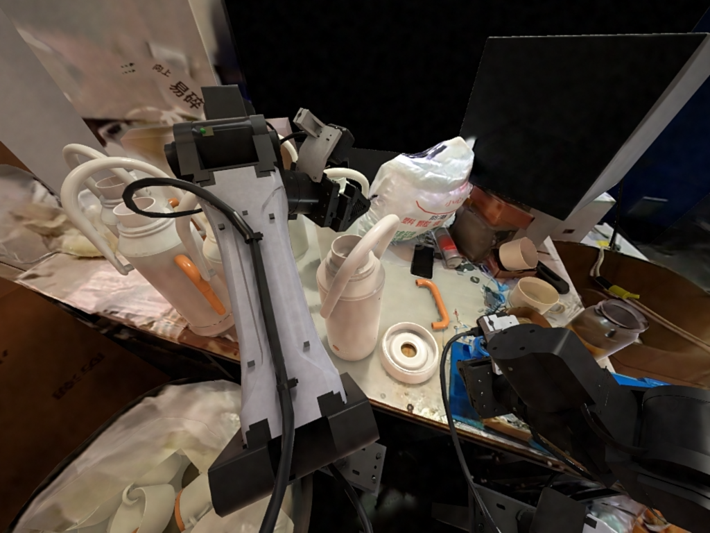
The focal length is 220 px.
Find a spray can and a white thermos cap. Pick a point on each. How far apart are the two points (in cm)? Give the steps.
Spray can: pixel (445, 248), depth ~ 87.9 cm
White thermos cap: pixel (411, 369), depth ~ 58.9 cm
Offset in the image plane ~ 39.9 cm
Depth offset = 87.9 - 58.9 = 29.0 cm
Total distance = sqrt(offset in the image plane**2 + depth offset**2) = sqrt(39.9**2 + 29.0**2) = 49.3 cm
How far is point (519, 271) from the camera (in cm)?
80.4
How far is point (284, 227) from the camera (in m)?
0.169
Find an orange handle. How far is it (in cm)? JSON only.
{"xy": [444, 315], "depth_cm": 70.0}
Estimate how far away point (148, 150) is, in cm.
116.6
